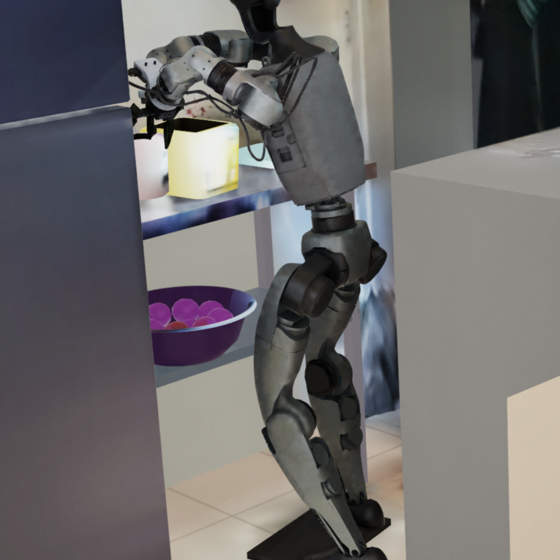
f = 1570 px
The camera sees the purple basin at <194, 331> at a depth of 10.8 ft.
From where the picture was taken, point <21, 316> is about 9.0 ft away.
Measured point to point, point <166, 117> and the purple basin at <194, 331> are 1.6 ft apart.
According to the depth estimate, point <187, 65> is 9.5 ft from the camera.
